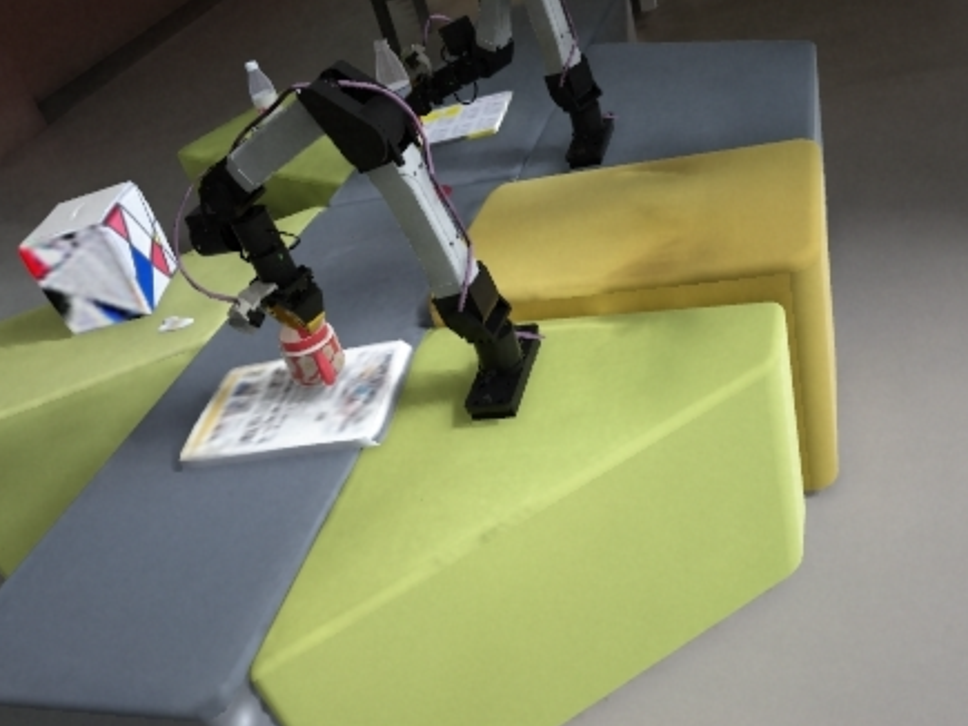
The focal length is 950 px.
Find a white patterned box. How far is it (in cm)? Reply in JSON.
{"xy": [130, 261], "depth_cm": 189.3}
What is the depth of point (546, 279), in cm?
150.0
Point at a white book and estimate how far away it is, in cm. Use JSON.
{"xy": [245, 406], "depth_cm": 152.4}
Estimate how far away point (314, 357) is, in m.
1.431
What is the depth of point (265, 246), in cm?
135.4
